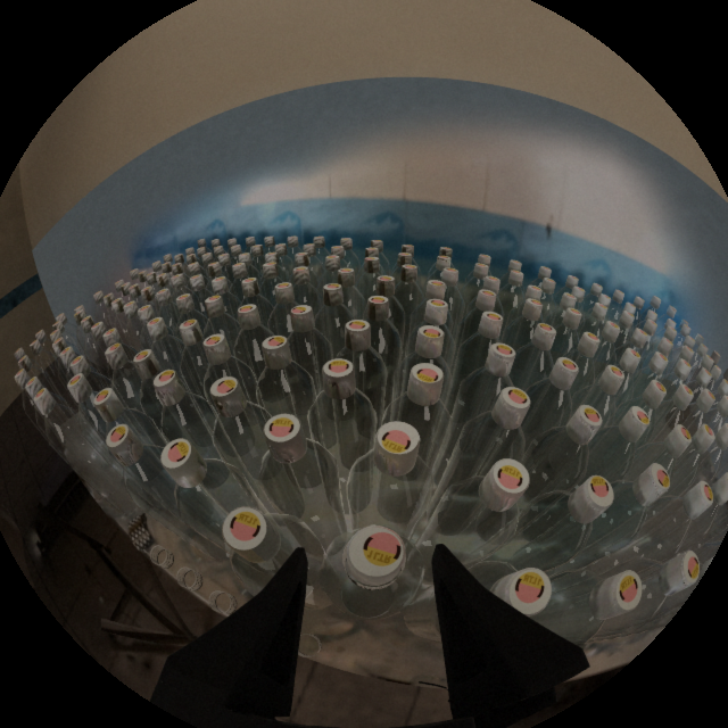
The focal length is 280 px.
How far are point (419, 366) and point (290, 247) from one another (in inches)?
22.82

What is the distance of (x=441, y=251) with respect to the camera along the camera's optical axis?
554mm

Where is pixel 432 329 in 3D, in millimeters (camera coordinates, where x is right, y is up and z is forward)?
(72, 36, 282)

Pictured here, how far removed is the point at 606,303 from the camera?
41.1cm

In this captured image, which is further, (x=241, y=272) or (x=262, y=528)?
(x=241, y=272)

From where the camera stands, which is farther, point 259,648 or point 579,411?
point 579,411

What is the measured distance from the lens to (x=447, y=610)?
72mm

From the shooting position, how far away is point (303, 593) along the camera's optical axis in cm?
8.4

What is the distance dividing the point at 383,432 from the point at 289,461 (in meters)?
0.072

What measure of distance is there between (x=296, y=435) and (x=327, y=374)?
6.6cm

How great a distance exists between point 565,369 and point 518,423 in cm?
9.6

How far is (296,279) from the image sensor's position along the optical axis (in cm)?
44.7

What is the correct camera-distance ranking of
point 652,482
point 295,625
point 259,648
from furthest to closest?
point 652,482
point 295,625
point 259,648

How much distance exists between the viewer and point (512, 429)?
205 millimetres

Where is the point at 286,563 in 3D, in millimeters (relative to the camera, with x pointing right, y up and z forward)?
(-29, -75, 82)

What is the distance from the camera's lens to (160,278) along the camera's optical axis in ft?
1.583

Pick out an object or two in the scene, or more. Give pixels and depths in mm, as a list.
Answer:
- water bottle (369, 544): 111 mm

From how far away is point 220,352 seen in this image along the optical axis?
273 millimetres
